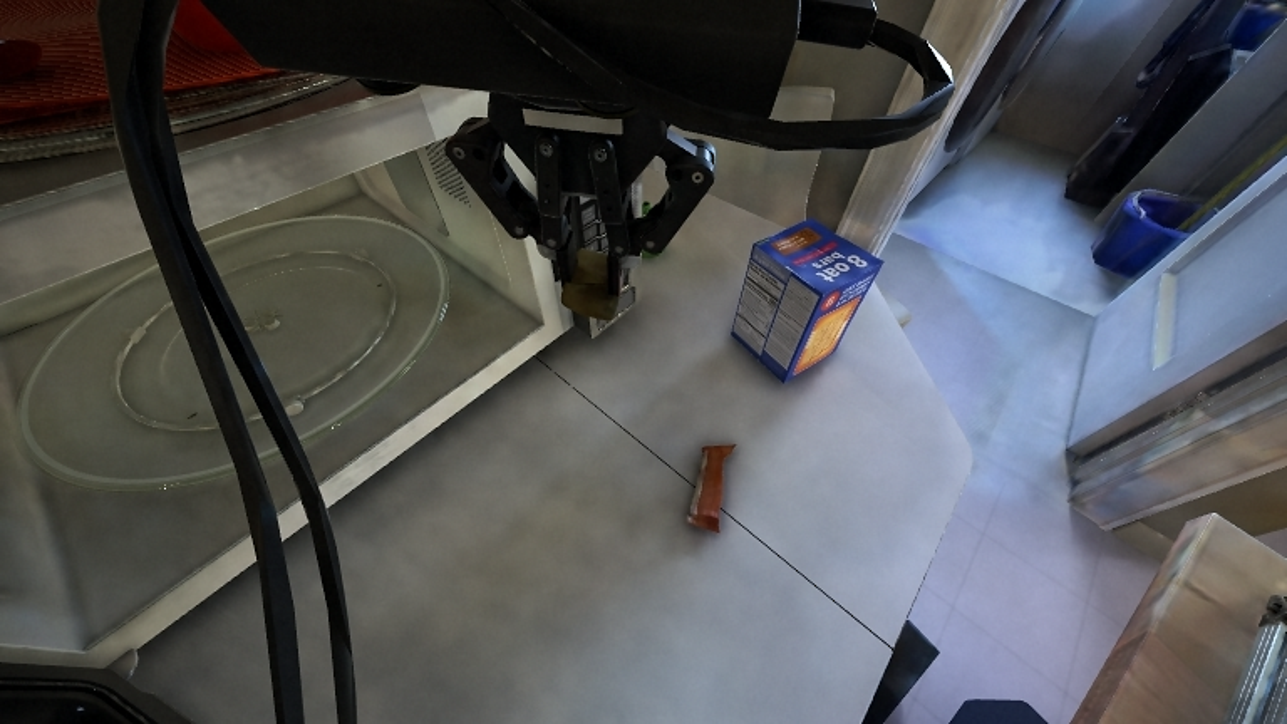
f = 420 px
Operator: Is the breadth of the blue snack box near (811,282) smaller than 2 inches?
Robot: No
Operator: How far does the camera sit from the blue snack box near (811,282) in inches?
Robot: 15.6 inches
Operator: What is the distance between the camera and the olive-brown block in inches?
Robot: 10.5 inches
Operator: camera to the orange sachet distance pls
Give it in inches.
Robot: 15.0 inches
